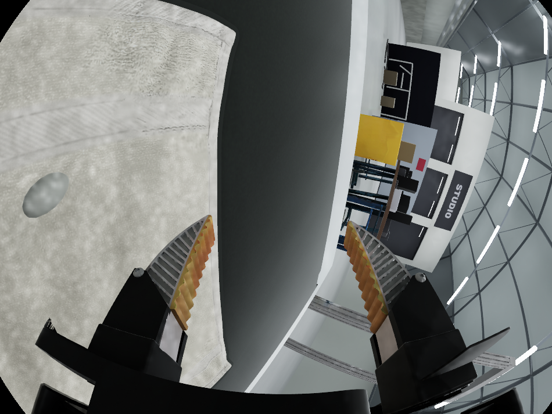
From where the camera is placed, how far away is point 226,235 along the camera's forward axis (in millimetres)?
227

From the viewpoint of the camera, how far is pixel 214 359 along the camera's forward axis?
0.263 meters

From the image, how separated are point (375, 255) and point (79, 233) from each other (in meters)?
0.149

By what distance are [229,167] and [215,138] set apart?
0.037m

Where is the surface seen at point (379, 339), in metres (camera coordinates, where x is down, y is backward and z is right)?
(0.048, -0.066, 0.037)

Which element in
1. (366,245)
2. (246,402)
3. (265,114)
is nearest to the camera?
(246,402)

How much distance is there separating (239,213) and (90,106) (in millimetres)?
175

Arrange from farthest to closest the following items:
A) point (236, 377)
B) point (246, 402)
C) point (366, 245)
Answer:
point (236, 377) → point (366, 245) → point (246, 402)

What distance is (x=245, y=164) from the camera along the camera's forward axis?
220mm

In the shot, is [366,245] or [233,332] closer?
[366,245]

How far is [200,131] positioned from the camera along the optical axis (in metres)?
0.154

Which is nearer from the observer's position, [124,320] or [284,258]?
[124,320]

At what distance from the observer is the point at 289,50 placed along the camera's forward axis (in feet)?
0.710

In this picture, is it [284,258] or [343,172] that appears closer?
[284,258]

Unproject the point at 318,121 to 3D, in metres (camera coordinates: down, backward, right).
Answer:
(-0.139, -0.345, 0.067)

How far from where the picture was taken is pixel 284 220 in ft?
1.130

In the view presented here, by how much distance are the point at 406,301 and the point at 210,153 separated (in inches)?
6.35

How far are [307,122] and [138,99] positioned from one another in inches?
9.81

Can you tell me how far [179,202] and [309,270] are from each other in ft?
1.640

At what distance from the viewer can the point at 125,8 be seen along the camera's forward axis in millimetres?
69

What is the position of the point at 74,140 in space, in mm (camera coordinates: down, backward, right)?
(-34, -80, -102)

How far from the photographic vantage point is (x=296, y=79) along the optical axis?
250 mm

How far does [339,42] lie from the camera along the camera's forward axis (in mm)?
327
